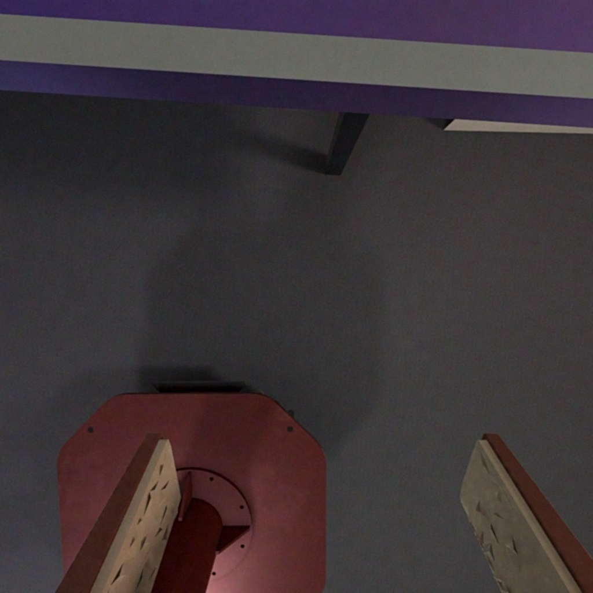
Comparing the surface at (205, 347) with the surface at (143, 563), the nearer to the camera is the surface at (143, 563).
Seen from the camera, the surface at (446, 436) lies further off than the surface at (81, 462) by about 25 cm.
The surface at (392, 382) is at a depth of 95 cm.
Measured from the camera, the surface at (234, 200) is 91 cm away.
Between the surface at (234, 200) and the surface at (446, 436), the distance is 87 cm.
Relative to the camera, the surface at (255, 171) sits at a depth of 90 cm.
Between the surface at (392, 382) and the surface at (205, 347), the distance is 52 cm.
